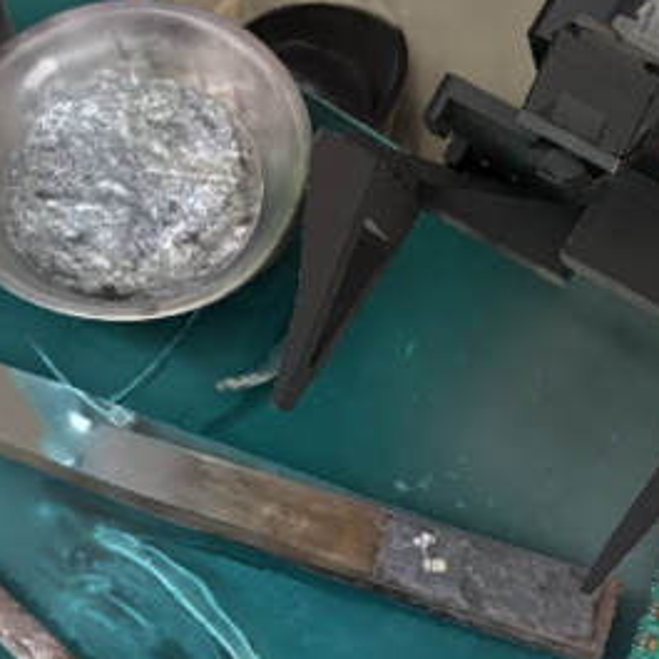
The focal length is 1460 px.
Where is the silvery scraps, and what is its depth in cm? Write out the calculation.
Pixel: (190, 195)
Edge pixels: (3, 186), (262, 186)
Apparent size = 262 - 3 = 259 px
True size ≈ 9.7 cm
Distance = focal length × true size / apparent size = 1460 × 9.7 / 259 = 54.7 cm
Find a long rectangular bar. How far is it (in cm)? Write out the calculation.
Pixel: (195, 463)
Edge pixels: (251, 549), (280, 465)
Apparent size = √((280 - 251)² + (549 - 465)²) = 89 px
True size ≈ 3.1 cm
Distance = focal length × true size / apparent size = 1460 × 3.1 / 89 = 50.9 cm
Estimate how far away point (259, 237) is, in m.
0.53
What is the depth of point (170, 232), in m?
0.54
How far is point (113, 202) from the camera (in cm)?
54.7
